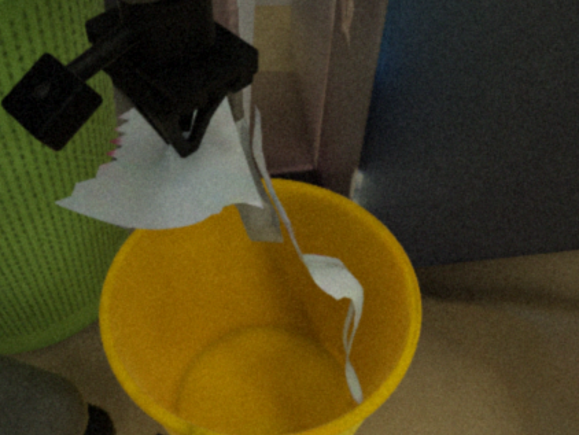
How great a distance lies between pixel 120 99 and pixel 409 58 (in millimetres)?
462

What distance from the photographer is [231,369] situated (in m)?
0.937

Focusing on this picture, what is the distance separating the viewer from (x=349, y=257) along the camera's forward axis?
0.838 metres

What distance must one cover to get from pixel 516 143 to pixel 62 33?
0.526m

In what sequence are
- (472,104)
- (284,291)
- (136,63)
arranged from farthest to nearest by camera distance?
(284,291)
(472,104)
(136,63)

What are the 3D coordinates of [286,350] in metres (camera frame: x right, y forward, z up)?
(-0.004, 0.955, -0.172)

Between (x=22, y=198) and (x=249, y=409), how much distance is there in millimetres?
380

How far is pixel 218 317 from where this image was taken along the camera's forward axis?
941mm

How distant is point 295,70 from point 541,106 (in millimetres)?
568

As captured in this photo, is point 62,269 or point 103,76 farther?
point 62,269

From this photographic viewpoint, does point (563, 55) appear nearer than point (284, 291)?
Yes

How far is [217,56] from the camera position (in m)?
0.454

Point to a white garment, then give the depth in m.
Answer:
(129,183), 0.542 m

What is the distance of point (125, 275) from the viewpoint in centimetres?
75.6

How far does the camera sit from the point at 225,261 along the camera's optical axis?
886 mm

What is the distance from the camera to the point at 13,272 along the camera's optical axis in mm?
796

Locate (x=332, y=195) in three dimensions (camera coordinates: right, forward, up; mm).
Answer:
(47, 807, 24)

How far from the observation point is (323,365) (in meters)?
0.943
